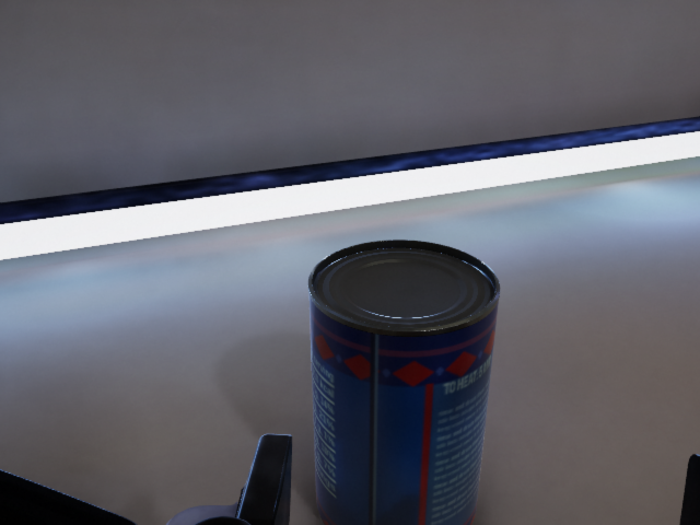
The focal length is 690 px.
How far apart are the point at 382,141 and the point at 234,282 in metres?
0.189

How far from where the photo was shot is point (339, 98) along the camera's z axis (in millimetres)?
570

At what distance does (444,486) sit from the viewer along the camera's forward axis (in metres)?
0.272

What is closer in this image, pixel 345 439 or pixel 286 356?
pixel 345 439

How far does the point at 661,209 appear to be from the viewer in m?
0.628

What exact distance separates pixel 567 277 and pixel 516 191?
0.578ft

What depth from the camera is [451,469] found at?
270 mm

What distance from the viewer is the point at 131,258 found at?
1.782 feet

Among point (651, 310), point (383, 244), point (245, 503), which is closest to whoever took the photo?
point (245, 503)

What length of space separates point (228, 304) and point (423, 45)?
0.274 meters

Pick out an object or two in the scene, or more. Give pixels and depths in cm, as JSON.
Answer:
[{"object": "blue can", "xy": [396, 388], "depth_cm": 24.6}]

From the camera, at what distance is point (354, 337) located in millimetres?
243

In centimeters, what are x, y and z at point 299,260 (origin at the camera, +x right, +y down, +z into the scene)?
(-4.0, -0.1, 53.8)

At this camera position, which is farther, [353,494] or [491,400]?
[491,400]

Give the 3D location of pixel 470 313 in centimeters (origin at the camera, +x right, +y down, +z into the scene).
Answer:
(4.4, 1.8, 25.0)

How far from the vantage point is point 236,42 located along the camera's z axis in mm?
522

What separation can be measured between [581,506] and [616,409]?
0.260 ft

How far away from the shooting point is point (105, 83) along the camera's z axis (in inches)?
19.76
